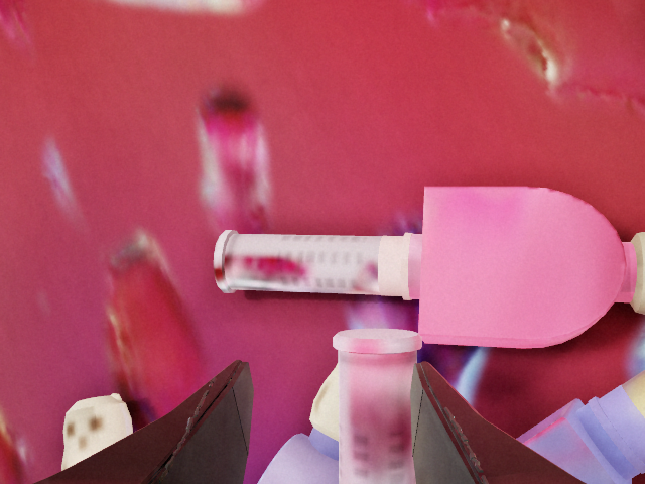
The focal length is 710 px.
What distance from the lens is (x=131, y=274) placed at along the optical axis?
0.925 ft

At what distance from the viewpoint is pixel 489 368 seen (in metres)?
0.243

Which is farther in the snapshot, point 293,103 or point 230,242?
point 293,103

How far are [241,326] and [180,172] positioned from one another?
0.069 m

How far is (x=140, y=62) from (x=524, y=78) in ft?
0.522

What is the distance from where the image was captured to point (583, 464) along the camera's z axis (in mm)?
180

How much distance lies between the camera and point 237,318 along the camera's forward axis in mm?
268

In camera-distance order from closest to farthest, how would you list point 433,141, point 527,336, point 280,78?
1. point 527,336
2. point 433,141
3. point 280,78

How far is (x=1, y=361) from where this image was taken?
286mm

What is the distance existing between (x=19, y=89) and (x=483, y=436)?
284 millimetres

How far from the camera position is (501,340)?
0.221 meters

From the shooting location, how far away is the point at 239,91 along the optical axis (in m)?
0.290

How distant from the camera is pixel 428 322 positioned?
225mm

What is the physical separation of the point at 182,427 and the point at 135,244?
0.192 m

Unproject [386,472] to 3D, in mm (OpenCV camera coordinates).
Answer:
(16, 57, 176)

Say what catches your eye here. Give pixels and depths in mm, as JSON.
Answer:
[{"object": "pink toy", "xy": [527, 288], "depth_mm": 220}]

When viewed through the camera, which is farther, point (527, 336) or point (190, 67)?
point (190, 67)

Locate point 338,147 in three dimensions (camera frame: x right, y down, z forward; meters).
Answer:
(0.006, -0.036, 0.275)
